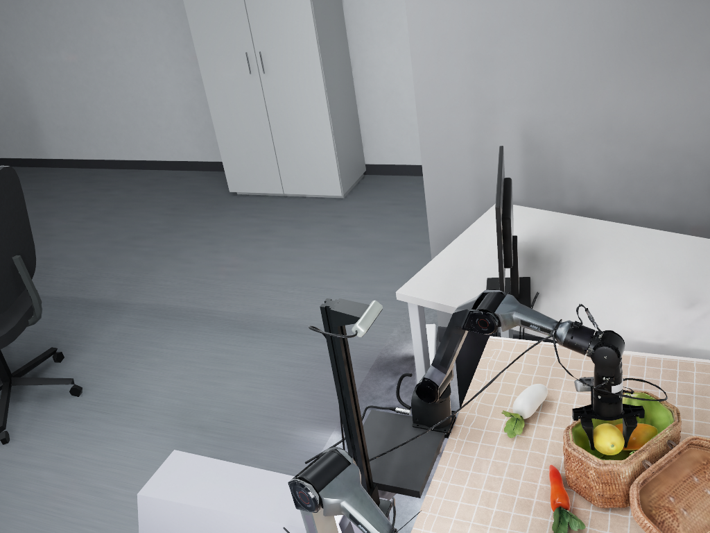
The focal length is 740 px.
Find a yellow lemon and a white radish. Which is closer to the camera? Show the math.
Yellow lemon: pixel (612, 444), depth: about 154.0 cm
White radish: pixel (525, 411), depth: about 179.5 cm
Compare the depths: 154.0 < 179.5
Closer: yellow lemon
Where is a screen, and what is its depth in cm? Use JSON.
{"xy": [505, 189], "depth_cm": 231.1}
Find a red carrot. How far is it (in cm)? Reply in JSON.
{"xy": [555, 475], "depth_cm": 162.0}
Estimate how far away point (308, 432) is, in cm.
302.0
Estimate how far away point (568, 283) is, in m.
2.34
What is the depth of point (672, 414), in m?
1.61
